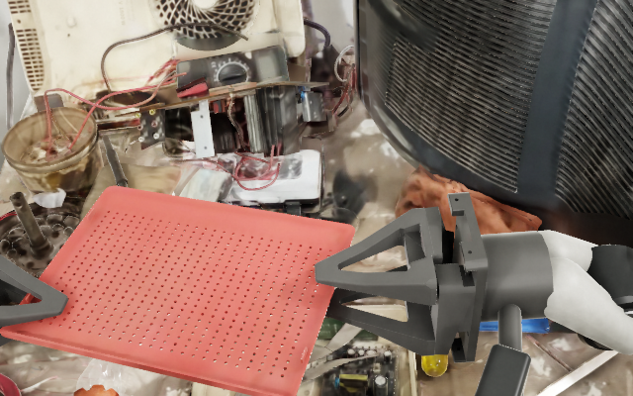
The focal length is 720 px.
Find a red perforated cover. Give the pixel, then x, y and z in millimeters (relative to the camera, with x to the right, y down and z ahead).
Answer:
(166, 281), at (-102, 57, 491)

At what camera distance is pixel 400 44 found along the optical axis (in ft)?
2.64

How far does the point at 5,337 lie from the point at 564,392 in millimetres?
494

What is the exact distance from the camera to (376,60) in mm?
866

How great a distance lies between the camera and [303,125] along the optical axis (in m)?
0.91

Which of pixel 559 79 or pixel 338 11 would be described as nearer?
pixel 559 79

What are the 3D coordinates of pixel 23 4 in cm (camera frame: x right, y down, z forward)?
(-38.5, -25.4, 94.6)

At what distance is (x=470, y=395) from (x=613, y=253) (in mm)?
259

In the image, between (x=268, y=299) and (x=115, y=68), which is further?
(x=115, y=68)

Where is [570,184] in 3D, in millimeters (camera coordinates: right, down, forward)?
(247, -13, 701)

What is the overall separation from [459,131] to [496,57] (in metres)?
0.10

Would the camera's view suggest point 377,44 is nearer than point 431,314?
No

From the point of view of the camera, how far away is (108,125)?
1.01 meters

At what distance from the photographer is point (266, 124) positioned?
0.81 metres

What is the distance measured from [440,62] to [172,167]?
0.33 metres

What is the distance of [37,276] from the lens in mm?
773

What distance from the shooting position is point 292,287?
480mm

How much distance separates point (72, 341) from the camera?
0.46 meters
